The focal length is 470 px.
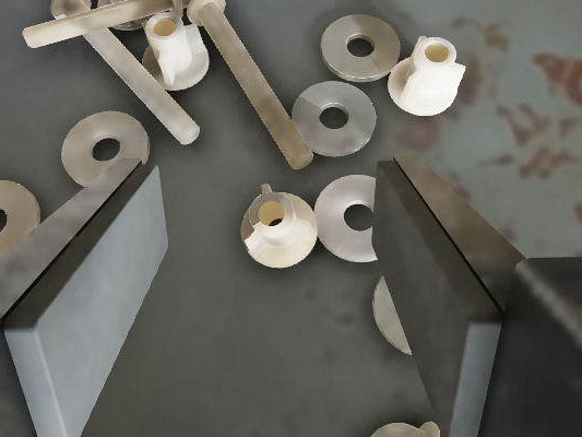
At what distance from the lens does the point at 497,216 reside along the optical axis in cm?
15.3

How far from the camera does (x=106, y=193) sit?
0.235 ft

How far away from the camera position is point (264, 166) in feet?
0.520

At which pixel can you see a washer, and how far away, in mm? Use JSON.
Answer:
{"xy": [111, 123], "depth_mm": 160}

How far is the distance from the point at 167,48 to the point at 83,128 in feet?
0.129

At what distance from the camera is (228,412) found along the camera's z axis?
0.132m

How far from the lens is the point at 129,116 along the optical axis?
0.529 feet

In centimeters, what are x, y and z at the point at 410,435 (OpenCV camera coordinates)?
(3.0, 5.4, 11.9)

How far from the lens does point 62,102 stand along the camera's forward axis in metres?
0.167

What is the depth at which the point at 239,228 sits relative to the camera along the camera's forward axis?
0.494 feet

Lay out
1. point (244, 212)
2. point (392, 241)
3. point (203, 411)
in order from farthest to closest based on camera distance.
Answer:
point (244, 212), point (203, 411), point (392, 241)

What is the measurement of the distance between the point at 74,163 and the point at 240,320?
0.076 meters

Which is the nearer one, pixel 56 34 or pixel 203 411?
pixel 203 411

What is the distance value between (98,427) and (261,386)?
46 millimetres

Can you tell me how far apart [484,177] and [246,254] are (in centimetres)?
8.2

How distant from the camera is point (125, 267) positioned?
0.068m

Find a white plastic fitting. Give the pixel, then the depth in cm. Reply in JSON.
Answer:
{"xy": [434, 71], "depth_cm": 15.1}

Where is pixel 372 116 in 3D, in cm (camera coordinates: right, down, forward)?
(2.8, -3.5, 16.2)

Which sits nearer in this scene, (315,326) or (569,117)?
(315,326)
